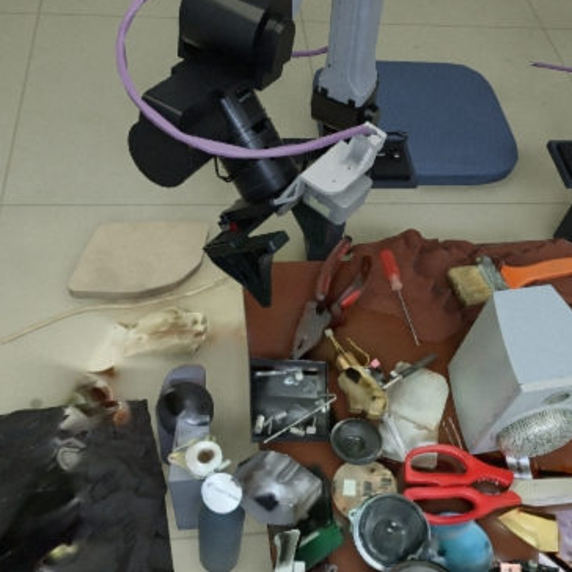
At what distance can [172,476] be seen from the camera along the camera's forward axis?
0.73 metres

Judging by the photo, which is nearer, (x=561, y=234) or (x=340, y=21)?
(x=340, y=21)

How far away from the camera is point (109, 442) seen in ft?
2.90

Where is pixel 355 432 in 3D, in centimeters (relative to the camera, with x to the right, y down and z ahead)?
(7.7, 16.3, 74.5)

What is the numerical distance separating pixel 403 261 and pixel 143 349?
40.3 cm

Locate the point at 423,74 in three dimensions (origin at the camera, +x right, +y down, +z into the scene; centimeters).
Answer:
(28.9, -44.4, 145.8)

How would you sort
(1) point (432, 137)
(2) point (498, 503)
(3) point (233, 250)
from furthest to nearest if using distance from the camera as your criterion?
1. (1) point (432, 137)
2. (2) point (498, 503)
3. (3) point (233, 250)

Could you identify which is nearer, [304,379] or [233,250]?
[233,250]

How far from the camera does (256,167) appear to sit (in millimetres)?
586

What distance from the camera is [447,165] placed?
1291 mm

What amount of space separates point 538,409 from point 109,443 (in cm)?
53.4

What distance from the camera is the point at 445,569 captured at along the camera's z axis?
632 mm

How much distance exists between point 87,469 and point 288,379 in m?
0.29

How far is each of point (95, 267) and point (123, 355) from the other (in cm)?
16.5

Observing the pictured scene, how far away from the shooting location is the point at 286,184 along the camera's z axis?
59.1 centimetres

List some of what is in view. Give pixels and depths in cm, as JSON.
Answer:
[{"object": "clear plastic container", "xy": [286, 497], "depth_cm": 68.0}, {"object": "orange paint brush", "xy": [470, 293], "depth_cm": 87.5}, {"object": "tall bottle", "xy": [223, 558], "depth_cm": 78.2}, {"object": "beige slab", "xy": [126, 275], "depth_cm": 108.6}]

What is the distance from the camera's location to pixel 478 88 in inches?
56.99

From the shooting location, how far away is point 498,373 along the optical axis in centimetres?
67.4
